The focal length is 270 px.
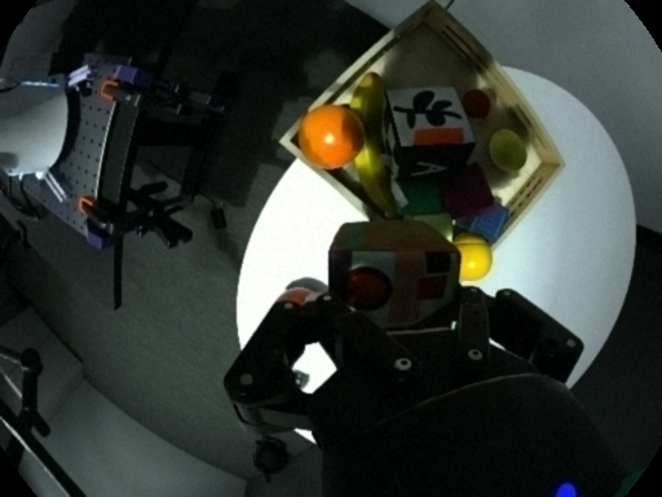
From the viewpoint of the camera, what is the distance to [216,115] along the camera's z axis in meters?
0.90

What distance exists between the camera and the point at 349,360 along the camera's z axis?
0.09 m

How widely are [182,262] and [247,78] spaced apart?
934mm

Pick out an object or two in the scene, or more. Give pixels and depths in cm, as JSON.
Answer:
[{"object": "yellow lemon", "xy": [506, 149], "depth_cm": 27.4}, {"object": "toy tomato", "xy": [479, 101], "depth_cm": 26.9}, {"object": "magenta cube", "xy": [463, 199], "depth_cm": 26.7}, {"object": "large orange fruit", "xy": [326, 130], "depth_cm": 23.7}]

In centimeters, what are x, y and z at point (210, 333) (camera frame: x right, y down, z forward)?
(-69.1, 48.4, 135.6)

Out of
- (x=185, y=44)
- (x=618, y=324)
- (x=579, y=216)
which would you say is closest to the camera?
(x=579, y=216)

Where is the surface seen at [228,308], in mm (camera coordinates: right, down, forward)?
(-538, 314, 1292)

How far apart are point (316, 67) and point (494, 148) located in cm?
91.0

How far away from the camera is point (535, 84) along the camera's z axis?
278 mm

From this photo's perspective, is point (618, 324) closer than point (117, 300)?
No

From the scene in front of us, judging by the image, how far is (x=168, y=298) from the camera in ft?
4.24

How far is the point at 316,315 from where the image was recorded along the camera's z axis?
0.12 metres

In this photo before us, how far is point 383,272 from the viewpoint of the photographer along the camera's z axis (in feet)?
0.43

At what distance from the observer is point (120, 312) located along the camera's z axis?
136.1 centimetres

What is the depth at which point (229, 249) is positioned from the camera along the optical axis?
3.876 feet

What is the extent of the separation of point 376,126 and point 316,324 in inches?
9.89

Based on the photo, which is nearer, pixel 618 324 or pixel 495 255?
pixel 495 255

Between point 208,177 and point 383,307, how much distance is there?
1.15 meters
